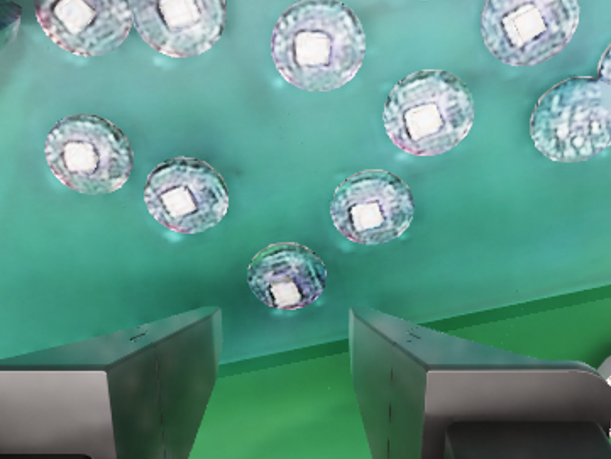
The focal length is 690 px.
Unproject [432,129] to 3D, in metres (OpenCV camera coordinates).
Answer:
(0.030, -0.024, 0.165)

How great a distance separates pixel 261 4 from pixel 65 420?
9.6cm

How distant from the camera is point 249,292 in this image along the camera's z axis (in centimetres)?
19.3

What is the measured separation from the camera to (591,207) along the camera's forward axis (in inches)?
7.00

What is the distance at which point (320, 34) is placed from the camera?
15.3cm

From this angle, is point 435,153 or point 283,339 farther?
point 283,339

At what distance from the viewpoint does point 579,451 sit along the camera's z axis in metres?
0.099

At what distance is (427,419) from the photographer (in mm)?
106

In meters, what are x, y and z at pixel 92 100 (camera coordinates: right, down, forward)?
(-0.051, -0.031, 0.165)

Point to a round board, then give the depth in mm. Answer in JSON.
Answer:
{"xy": [285, 268], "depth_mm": 185}

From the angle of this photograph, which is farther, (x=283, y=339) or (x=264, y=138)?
(x=283, y=339)

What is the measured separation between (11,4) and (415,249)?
0.371ft

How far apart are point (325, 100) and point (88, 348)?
80 mm

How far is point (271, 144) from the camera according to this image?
0.557ft

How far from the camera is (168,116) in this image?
0.166 m

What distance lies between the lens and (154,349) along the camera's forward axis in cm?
12.4

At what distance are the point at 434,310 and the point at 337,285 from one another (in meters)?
0.029

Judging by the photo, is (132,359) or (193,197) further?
(193,197)
